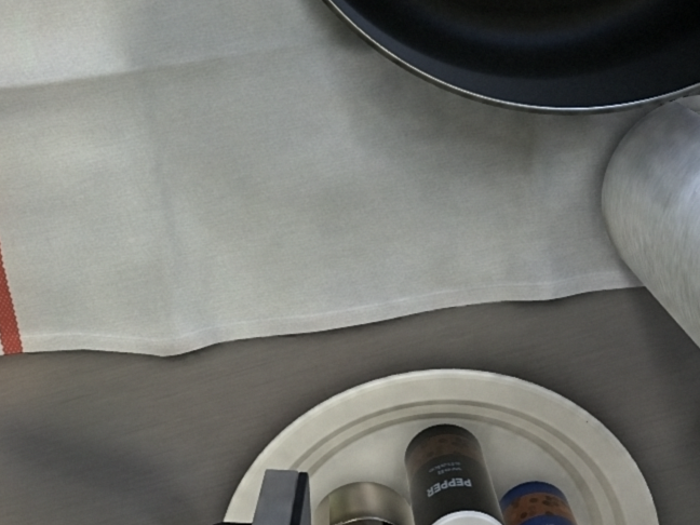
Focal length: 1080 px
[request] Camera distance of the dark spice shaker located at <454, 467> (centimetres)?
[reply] The depth is 49.6 centimetres.
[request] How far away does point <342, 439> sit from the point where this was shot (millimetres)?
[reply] Its depth is about 534 millimetres.
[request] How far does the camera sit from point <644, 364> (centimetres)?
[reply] It's 53.8 centimetres away.
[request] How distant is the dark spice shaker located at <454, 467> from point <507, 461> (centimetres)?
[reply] Approximately 6.1 centimetres.
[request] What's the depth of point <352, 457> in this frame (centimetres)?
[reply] Point <352, 457> sits about 54.4 centimetres away.
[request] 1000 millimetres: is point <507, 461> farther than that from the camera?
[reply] no
